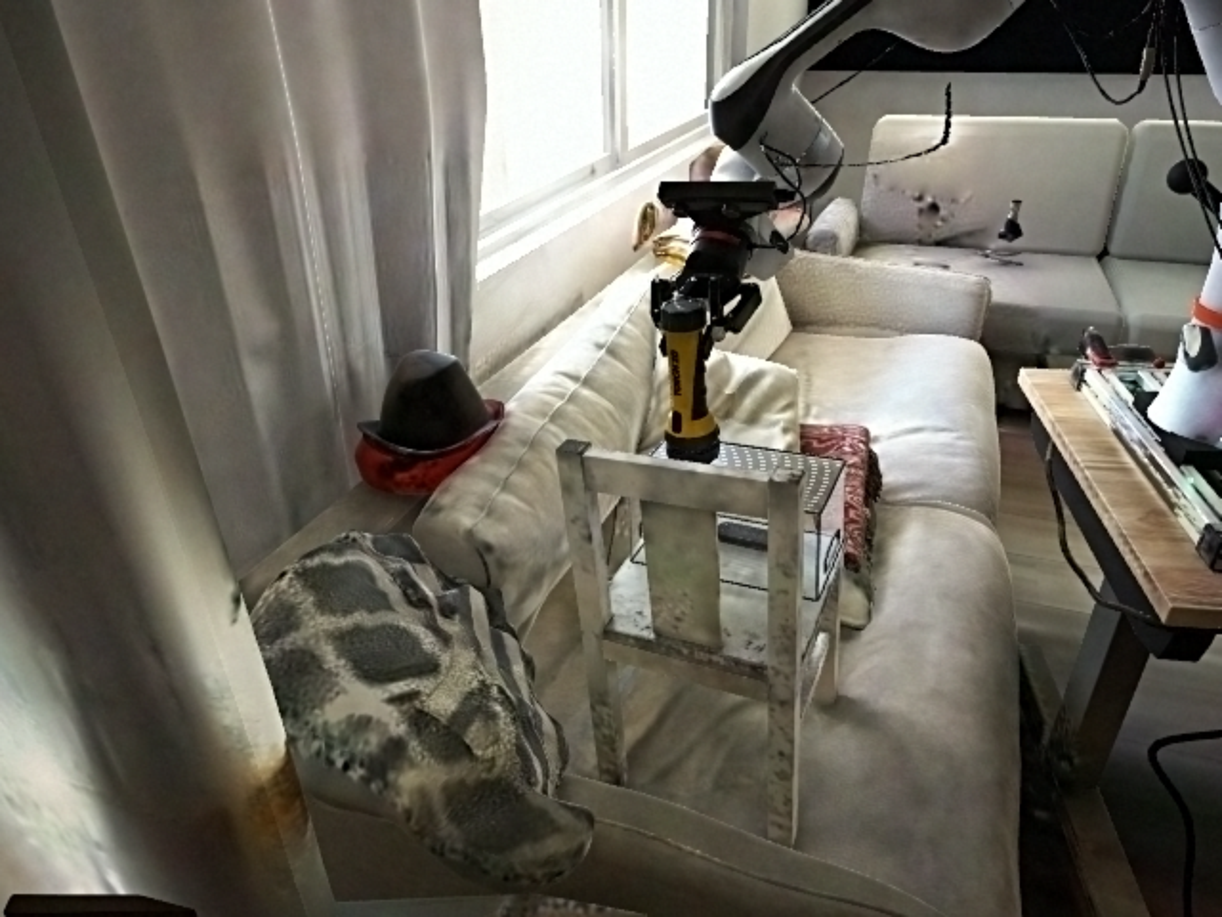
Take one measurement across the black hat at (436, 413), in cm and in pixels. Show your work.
Real size ≈ 14.3 cm
Edge pixels: (389, 381), (473, 439)
Size in the image = √((473 - 389)² + (439 - 381)²) = 102 px
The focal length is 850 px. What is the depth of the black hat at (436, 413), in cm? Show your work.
Depth = focal length · real size / size in the image = 850 · 14.3 / 102 = 119.2 cm
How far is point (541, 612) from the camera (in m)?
1.501
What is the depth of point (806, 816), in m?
1.099
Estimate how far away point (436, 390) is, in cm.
117.0
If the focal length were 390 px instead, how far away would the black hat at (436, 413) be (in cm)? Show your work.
Depth = focal length · real size / size in the image = 390 · 14.3 / 102 = 54.7 cm
